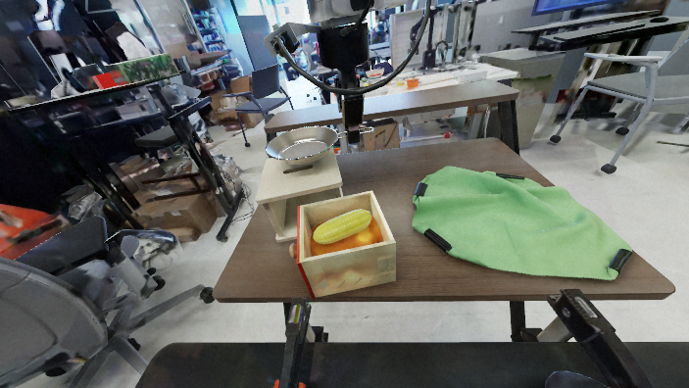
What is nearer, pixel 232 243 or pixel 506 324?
pixel 506 324

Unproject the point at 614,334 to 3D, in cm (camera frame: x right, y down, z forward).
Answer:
(21.0, 11.1, 18.5)

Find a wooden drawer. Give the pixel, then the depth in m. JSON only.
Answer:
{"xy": [333, 269], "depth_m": 0.296}

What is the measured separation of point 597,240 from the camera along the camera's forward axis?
0.34m

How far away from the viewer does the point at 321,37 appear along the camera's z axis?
305 mm

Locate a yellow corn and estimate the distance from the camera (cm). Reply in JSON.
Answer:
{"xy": [357, 219], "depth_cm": 32.2}

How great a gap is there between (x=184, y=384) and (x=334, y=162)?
0.36 meters

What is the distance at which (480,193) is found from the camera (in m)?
0.45

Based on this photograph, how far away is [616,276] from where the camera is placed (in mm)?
300

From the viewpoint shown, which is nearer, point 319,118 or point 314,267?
point 314,267

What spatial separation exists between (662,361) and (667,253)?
4.665 ft

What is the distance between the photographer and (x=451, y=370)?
21.3 centimetres

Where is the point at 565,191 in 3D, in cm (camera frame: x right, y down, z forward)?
(39.2, -0.4, 41.5)

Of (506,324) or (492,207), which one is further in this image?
(506,324)

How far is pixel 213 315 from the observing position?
3.434ft

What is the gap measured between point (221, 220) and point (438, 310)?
1494 millimetres

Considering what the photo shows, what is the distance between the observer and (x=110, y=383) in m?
0.86

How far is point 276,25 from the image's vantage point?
0.27 meters

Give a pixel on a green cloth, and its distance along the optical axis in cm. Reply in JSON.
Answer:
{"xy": [513, 224], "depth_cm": 38.2}

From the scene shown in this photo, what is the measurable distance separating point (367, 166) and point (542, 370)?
1.569ft

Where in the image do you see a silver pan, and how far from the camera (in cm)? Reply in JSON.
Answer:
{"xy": [281, 146], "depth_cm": 44.0}
